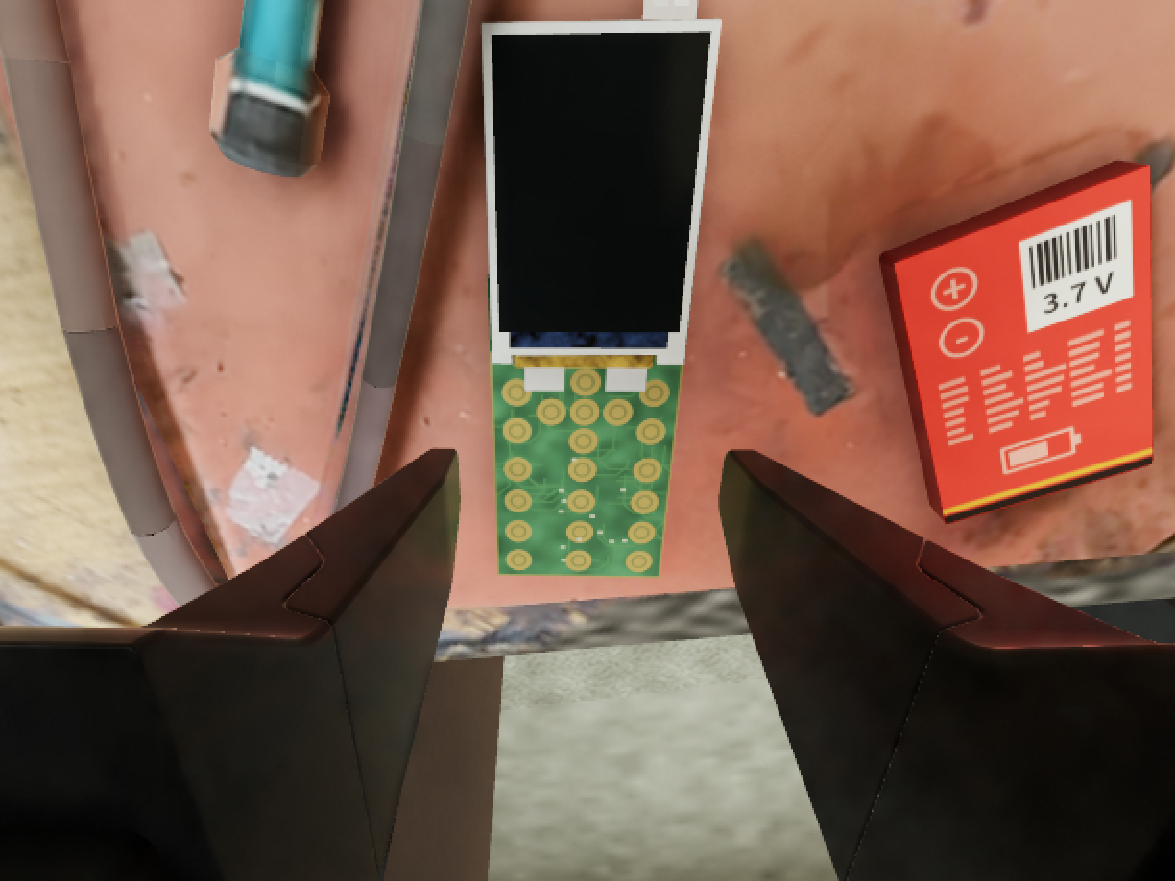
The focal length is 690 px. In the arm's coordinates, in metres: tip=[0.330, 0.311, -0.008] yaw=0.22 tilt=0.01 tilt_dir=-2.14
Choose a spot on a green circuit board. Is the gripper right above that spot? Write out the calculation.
Green circuit board: at (550, 476)
Going straight down, the gripper lands at: (584, 431)
Gap right in the picture: about -0.005 m
Gap up in the picture: about -0.010 m
Picture right, in the arm's axes = (cos(yaw), sin(yaw)) = (cos(0.22), sin(0.22)) = (0.976, 0.218)
Picture up, in the arm's axes = (-sin(yaw), cos(yaw)) = (-0.218, 0.976)
Move = gap right * picture right + gap up * picture up = -0.005 * (0.976, 0.218) + (-0.010) * (-0.218, 0.976) = (-0.003, -0.011) m
Target = tip + move = (0.330, 0.311) + (-0.003, -0.011) = (0.327, 0.300) m
Length of the move = sqrt((-0.003)^2 + (-0.011)^2) = 0.011 m
Lined up (within 0.02 m)? 0.011 < 0.02, so yes
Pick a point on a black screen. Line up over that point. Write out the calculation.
Black screen: at (575, 123)
Going straight down, the gripper lands at: (584, 431)
Gap right in the picture: about -0.002 m
Gap up in the picture: about 0.050 m
Picture right, in the arm's axes = (cos(yaw), sin(yaw)) = (cos(0.22), sin(0.22)) = (0.976, 0.218)
Picture up, in the arm's axes = (-sin(yaw), cos(yaw)) = (-0.218, 0.976)
Move = gap right * picture right + gap up * picture up = -0.002 * (0.976, 0.218) + 0.050 * (-0.218, 0.976) = (-0.013, 0.048) m
Target = tip + move = (0.330, 0.311) + (-0.013, 0.048) = (0.317, 0.359) m
Length of the move = sqrt((-0.013)^2 + 0.048^2) = 0.050 m
Lined up to begin with (within 0.02 m)? 0.050 >= 0.02, so no
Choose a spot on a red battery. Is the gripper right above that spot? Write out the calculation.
Red battery: at (1047, 367)
Going straight down, the gripper lands at: (584, 431)
Gap right in the picture: about 0.074 m
Gap up in the picture: about 0.013 m
Picture right, in the arm's axes = (cos(yaw), sin(yaw)) = (cos(0.22), sin(0.22)) = (0.976, 0.218)
Picture up, in the arm's axes = (-sin(yaw), cos(yaw)) = (-0.218, 0.976)
Move = gap right * picture right + gap up * picture up = 0.074 * (0.976, 0.218) + 0.013 * (-0.218, 0.976) = (0.069, 0.029) m
Target = tip + move = (0.330, 0.311) + (0.069, 0.029) = (0.399, 0.340) m
Length of the move = sqrt(0.069^2 + 0.029^2) = 0.075 m
Lined up (within 0.02 m)? 0.075 >= 0.02, so no
